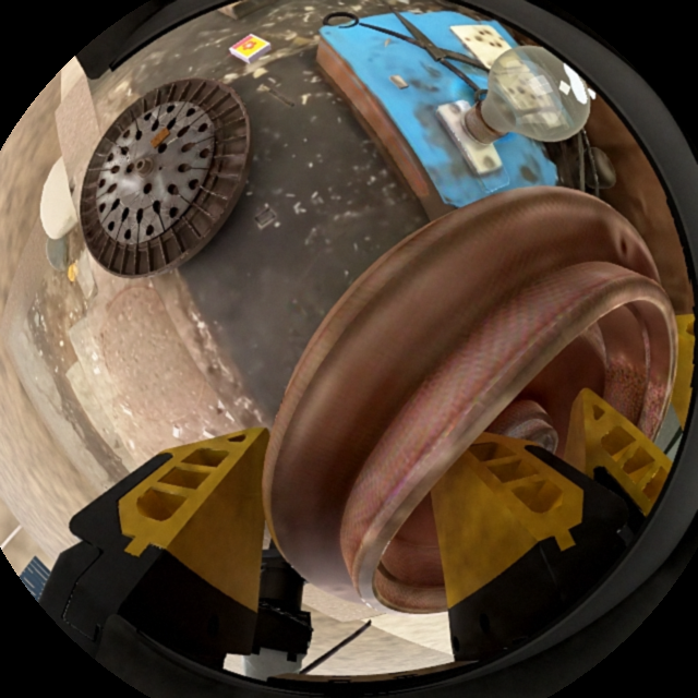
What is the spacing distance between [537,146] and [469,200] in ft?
0.315

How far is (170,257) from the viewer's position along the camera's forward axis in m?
0.175

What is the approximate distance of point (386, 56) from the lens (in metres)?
0.120

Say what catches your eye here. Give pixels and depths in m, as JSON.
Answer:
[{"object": "round slotted metal disc", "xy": [130, 195], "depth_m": 0.151}, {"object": "yellow pink matchbox", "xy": [254, 50], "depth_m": 0.139}, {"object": "dark metal scissors", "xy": [431, 50], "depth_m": 0.114}]

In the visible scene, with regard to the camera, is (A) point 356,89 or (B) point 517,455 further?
(A) point 356,89

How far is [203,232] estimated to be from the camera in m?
0.171

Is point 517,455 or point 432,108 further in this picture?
point 432,108

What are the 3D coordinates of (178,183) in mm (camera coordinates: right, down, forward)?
(-127, -123, 153)

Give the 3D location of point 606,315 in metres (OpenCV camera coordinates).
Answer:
(0.092, -0.012, 0.068)

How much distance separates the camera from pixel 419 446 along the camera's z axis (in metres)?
0.040

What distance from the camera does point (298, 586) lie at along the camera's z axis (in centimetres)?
27.0

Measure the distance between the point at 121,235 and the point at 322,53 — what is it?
22.7 cm

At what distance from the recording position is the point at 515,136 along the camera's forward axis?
140 millimetres

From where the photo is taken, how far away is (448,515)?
6.7 cm

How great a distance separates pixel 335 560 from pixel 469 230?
8.7cm

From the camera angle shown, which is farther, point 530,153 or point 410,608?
point 530,153

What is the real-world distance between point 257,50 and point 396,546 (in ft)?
1.245

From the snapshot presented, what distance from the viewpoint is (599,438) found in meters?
0.060
